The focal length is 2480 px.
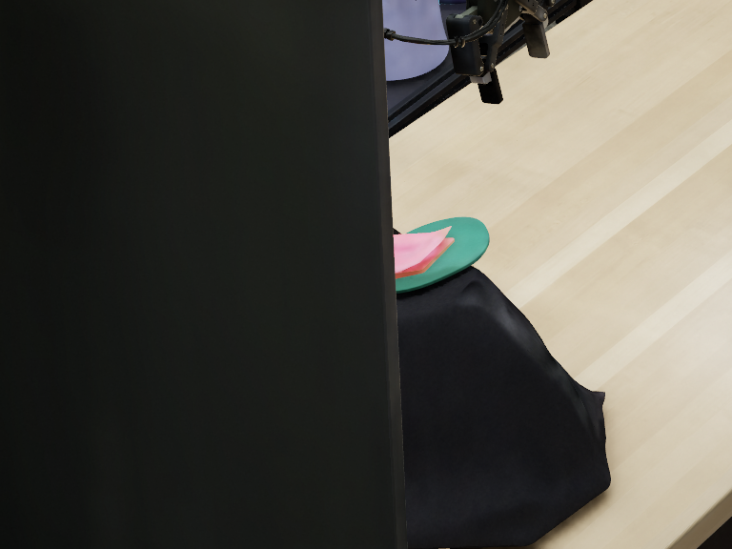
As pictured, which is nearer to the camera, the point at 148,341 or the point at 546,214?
the point at 148,341

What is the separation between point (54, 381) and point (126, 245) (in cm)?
15.4

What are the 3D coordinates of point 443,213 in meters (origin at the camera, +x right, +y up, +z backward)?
(0.080, 0.062, -2.552)

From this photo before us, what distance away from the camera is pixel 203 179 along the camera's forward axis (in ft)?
4.802

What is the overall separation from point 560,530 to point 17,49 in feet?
2.901

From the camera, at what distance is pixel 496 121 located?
268.1 cm

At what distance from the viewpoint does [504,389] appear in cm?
217.8

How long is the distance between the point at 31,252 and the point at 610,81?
4.184ft

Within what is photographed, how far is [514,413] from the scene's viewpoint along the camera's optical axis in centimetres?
218.1

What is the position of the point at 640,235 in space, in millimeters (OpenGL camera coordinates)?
(278, 39, -2514)

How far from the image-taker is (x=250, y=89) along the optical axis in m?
1.403

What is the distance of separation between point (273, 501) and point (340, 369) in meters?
0.145

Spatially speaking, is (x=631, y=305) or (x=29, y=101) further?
(x=631, y=305)

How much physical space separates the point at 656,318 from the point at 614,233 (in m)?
0.141

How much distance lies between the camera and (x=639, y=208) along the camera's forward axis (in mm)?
2551

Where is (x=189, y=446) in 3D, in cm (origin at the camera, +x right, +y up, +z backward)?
(-11.5, -11.2, -161.7)

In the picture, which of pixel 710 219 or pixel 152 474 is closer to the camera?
pixel 152 474

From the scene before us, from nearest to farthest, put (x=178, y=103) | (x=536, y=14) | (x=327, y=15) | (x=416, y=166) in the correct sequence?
(x=327, y=15) → (x=178, y=103) → (x=536, y=14) → (x=416, y=166)

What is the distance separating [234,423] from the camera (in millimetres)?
1583

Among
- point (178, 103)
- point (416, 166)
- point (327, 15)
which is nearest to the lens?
point (327, 15)

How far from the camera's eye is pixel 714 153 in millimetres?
2623

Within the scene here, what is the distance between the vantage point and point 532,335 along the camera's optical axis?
2.187m

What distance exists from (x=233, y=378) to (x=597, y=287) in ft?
3.105
